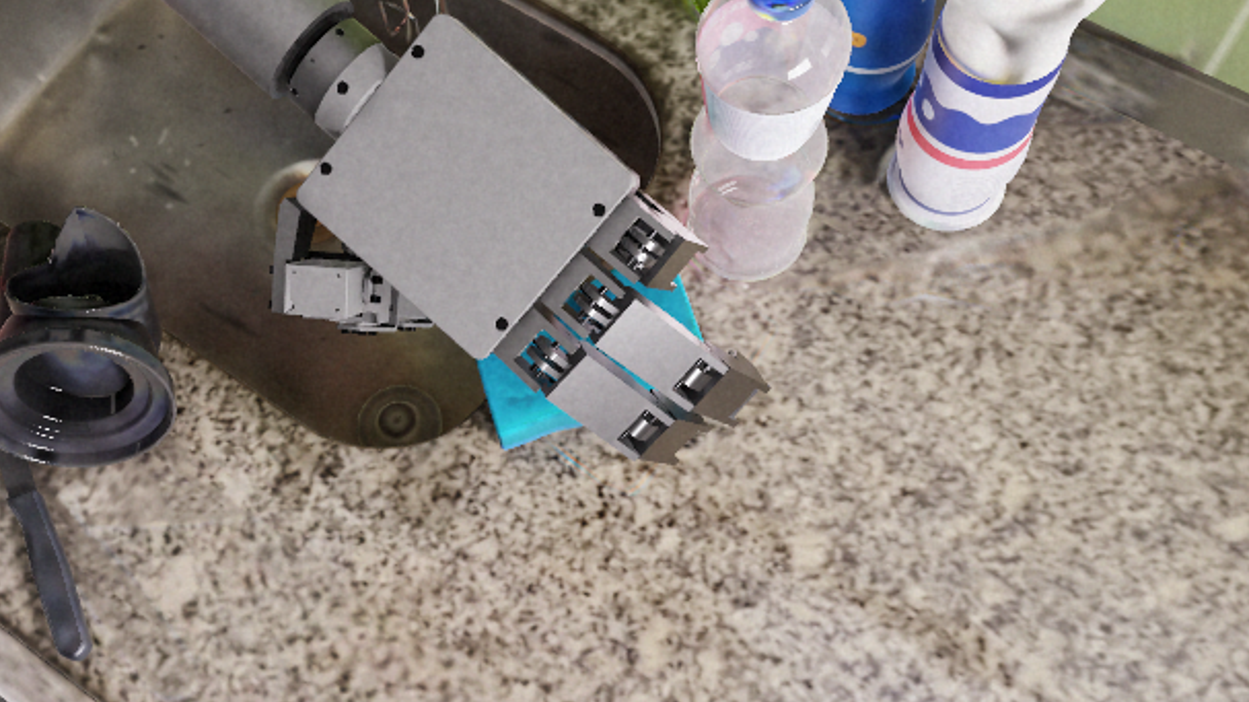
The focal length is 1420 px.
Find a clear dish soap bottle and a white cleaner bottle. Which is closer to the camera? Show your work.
Clear dish soap bottle: at (756, 223), depth ≈ 69.0 cm
White cleaner bottle: at (976, 56), depth ≈ 61.3 cm
Comparison: 61.3 < 69.0
Closer: white cleaner bottle
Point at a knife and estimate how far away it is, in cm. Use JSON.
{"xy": [27, 507], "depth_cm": 72.7}
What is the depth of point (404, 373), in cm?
91.2
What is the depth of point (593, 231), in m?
0.550
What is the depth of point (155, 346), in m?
0.739
